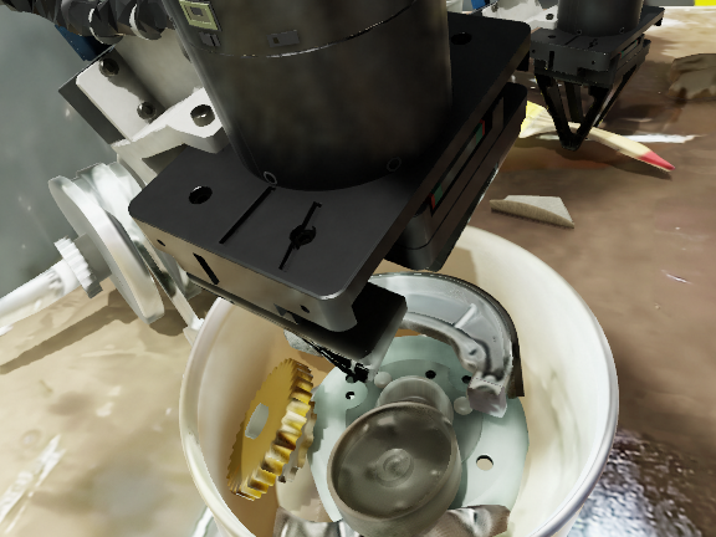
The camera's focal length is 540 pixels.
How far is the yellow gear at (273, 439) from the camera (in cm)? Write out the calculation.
Actual size: about 6.1 cm
Opposite edges: (250, 499), (303, 364)
Size in pixels = sqrt((303 - 250)^2 + (499 - 364)^2) = 145 px
Depth = focal length * actual size / size in pixels = 540 * 6.1 / 145 = 22.7 cm
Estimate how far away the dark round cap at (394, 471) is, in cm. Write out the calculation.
Actual size: about 5.2 cm
Opposite edges: (334, 501), (457, 440)
Size in pixels = sqrt((457 - 334)^2 + (501 - 440)^2) = 137 px
Depth = focal length * actual size / size in pixels = 540 * 5.2 / 137 = 20.5 cm
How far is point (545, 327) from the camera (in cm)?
27.0
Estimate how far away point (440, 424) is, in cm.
22.4
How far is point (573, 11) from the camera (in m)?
0.38
